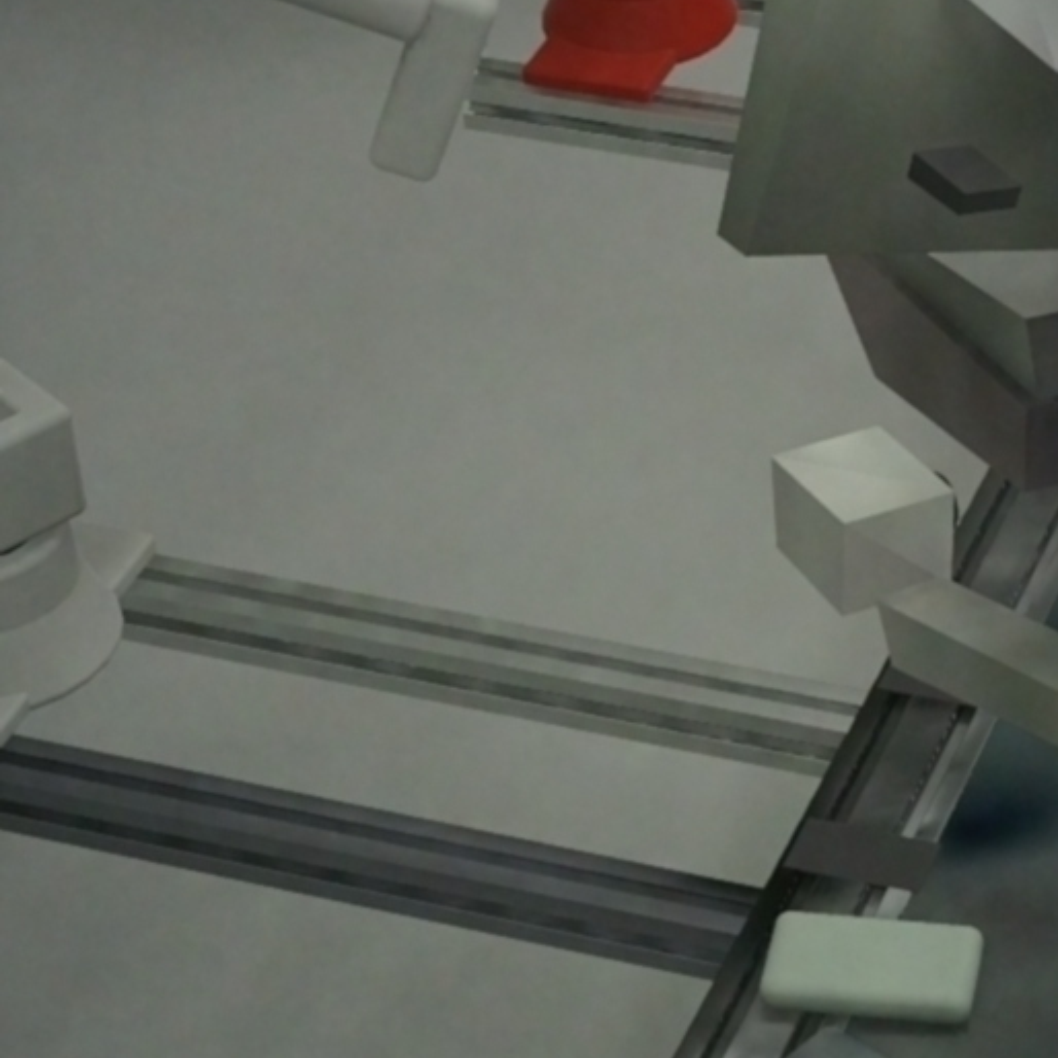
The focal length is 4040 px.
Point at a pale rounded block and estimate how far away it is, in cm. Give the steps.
Position in the image: (879, 970)
Opposite edges: (768, 958), (977, 977)
Span in the image = √((977 − 768)² + (977 − 958)²) = 210 px
True span ≈ 8.3 cm
Distance = focal length × true span / span in the image = 4040 × 8.3 / 210 = 159.7 cm
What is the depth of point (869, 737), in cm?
173.3
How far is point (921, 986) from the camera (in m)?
1.585
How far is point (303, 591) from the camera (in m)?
1.818
